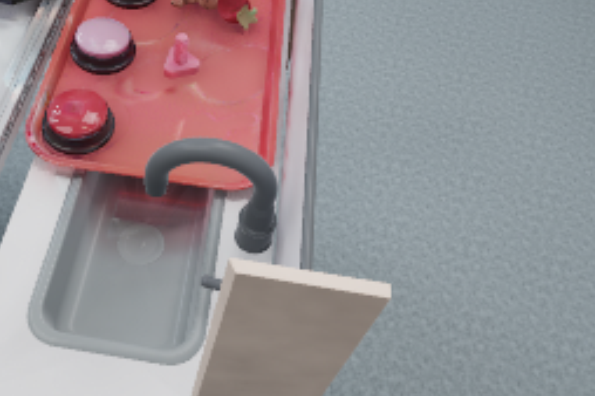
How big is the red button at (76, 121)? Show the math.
Physical size ≈ 8.4 cm
Edges: (42, 121), (114, 121)
Apparent size = 114 - 42 = 72 px
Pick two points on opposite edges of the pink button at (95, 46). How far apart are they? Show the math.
Physical size ≈ 8.4 cm
Edges: (70, 46), (135, 46)
Apparent size = 135 - 70 = 65 px
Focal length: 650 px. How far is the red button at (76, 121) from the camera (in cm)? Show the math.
Depth = focal length · physical size / apparent size = 650 · 8.4 / 72 = 75.8 cm
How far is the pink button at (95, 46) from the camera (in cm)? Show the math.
Depth = focal length · physical size / apparent size = 650 · 8.4 / 65 = 84.0 cm
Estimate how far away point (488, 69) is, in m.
2.016
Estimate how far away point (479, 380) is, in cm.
138.9
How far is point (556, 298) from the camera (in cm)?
153.0
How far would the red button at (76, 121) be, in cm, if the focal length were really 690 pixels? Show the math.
Depth = focal length · physical size / apparent size = 690 · 8.4 / 72 = 80.5 cm
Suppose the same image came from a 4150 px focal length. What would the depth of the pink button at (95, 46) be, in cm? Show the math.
Depth = focal length · physical size / apparent size = 4150 · 8.4 / 65 = 536.3 cm
